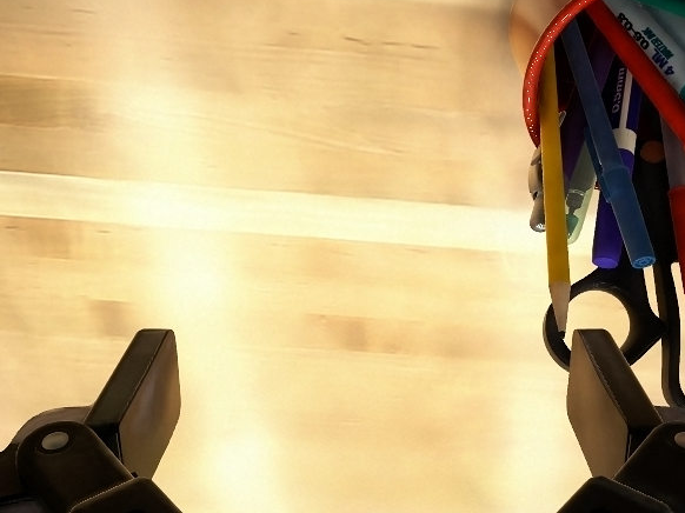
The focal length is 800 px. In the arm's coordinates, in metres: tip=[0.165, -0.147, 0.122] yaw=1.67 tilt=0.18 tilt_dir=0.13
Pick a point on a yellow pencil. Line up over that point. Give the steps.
Yellow pencil: at (553, 234)
Going straight down, the gripper lands at: (372, 28)
Error right in the image ≈ 0.061 m
Error up in the image ≈ -0.028 m
Image right, in the arm's axes = (cos(yaw), sin(yaw)) = (cos(1.67), sin(1.67)) = (-0.099, 0.995)
Image up, in the arm's axes = (-sin(yaw), cos(yaw)) = (-0.995, -0.099)
Move = error right * image right + error up * image up = 0.061 * (-0.099, 0.995) + (-0.028) * (-0.995, -0.099) = (0.022, 0.063) m
New position = tip + move = (0.165, -0.147) + (0.022, 0.063) = (0.187, -0.084) m
Length of the move = sqrt(0.022^2 + 0.063^2) = 0.067 m
Lined up before moving (within 0.02 m)? 0.067 >= 0.02, so no
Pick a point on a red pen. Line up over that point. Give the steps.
Red pen: at (634, 54)
Going straight down, the gripper lands at: (372, 28)
Error right in the image ≈ 0.102 m
Error up in the image ≈ 0.010 m (measured parallel to the ground, though from here the point appears below the landing spot)
Image right, in the arm's axes = (cos(yaw), sin(yaw)) = (cos(1.67), sin(1.67)) = (-0.099, 0.995)
Image up, in the arm's axes = (-sin(yaw), cos(yaw)) = (-0.995, -0.099)
Move = error right * image right + error up * image up = 0.102 * (-0.099, 0.995) + 0.010 * (-0.995, -0.099) = (-0.020, 0.100) m
New position = tip + move = (0.165, -0.147) + (-0.020, 0.100) = (0.145, -0.047) m
Length of the move = sqrt((-0.020)^2 + 0.100^2) = 0.102 m
Lined up before moving (within 0.02 m)? 0.102 >= 0.02, so no
